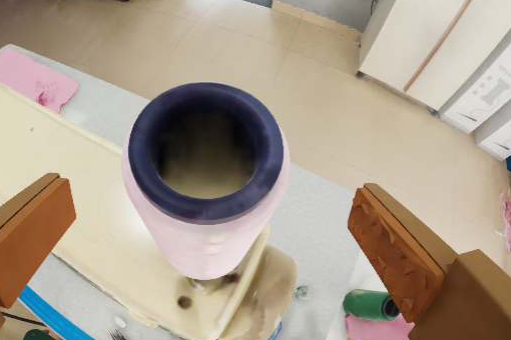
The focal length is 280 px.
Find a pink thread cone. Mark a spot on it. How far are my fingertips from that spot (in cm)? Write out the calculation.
Where the fingertips would meet: pixel (209, 207), depth ~ 6.6 cm
Pink thread cone: pixel (206, 185), depth ~ 12.9 cm
Forward = object depth - fingertip depth = 12.9 - 6.6 = 6.3 cm
Right of the fingertips ~ -0.3 cm
Down from the fingertips ~ 0.2 cm
Straight-line distance = sqrt(forward**2 + right**2 + down**2) = sqrt(6.3**2 + (-0.3)**2 + 0.2**2) = 6.3 cm
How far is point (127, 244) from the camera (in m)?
0.154
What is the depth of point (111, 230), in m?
0.157
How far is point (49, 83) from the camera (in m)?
0.475
